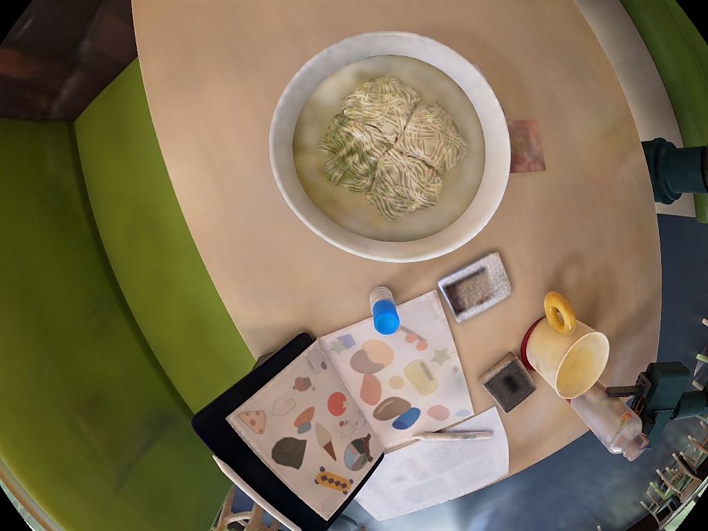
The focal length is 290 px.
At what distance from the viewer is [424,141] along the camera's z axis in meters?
0.231

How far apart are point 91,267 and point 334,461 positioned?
0.797 m

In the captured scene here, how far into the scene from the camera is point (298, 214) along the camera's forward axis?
0.225 m

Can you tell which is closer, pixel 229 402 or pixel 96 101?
pixel 229 402

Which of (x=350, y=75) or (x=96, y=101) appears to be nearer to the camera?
(x=350, y=75)

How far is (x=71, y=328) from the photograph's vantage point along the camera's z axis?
0.452 m

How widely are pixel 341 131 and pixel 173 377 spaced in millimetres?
848

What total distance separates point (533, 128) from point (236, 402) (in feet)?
1.580

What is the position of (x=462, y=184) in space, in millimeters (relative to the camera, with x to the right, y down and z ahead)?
(98, -73, 240)

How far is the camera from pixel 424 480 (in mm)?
409

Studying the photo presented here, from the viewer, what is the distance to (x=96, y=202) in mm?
606

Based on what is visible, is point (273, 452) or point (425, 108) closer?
point (425, 108)

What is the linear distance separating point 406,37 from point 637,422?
20.21 inches

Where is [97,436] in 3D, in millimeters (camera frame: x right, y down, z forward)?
(-597, 398, 389)

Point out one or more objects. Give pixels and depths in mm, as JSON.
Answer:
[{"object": "dark rectangular block", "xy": [512, 385], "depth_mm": 345}, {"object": "cream mug", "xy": [553, 343], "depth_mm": 289}, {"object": "white bowl", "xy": [317, 211], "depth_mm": 246}, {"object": "bottle", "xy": [592, 406], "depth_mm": 272}, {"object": "patterned booklet", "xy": [410, 387], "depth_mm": 363}, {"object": "noodles", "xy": [428, 140], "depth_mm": 231}]

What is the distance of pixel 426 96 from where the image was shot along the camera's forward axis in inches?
8.86

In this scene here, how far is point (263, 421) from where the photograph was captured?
0.896ft

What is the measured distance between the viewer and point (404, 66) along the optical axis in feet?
0.720
